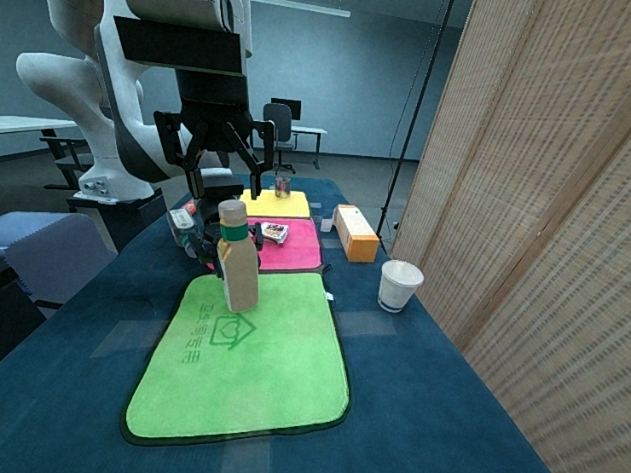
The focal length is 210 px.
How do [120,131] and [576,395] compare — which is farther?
[576,395]

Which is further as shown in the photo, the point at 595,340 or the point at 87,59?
the point at 87,59

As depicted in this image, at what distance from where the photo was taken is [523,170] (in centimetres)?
74.7

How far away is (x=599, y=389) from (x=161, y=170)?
1.01 m

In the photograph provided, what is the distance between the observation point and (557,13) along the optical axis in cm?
68.9

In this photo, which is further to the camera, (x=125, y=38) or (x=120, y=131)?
(x=120, y=131)

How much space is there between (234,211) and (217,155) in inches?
7.51

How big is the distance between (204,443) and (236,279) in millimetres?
200

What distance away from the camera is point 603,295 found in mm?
490

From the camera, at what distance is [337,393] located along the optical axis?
298mm

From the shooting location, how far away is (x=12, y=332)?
40.7cm

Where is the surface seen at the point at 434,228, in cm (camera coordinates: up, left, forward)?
(4.1, -68.5, 122.6)

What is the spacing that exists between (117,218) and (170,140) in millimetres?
712

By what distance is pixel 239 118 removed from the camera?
0.822 feet

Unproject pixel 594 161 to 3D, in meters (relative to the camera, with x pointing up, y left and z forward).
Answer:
(0.191, -0.713, 0.551)

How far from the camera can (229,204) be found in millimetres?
315

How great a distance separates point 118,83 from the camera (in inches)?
13.79
